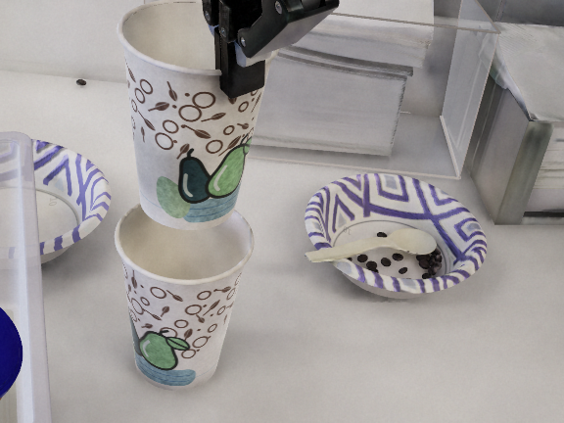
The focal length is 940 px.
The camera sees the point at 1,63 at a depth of 37.2 inches.
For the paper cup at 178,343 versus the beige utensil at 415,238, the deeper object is the beige utensil.
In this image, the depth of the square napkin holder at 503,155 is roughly 32.5 inches.
